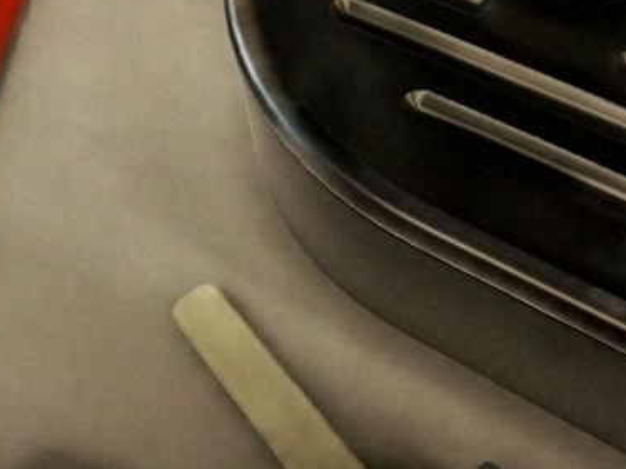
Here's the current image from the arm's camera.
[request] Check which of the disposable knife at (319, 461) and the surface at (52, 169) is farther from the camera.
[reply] The surface at (52, 169)
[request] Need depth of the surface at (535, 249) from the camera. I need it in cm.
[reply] Roughly 9.8 cm
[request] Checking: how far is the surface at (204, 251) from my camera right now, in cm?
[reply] Roughly 14.2 cm
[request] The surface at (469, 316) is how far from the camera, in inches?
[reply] Roughly 4.4 in
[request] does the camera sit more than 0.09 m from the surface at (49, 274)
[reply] Yes
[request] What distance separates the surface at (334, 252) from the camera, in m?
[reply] Roughly 0.126 m
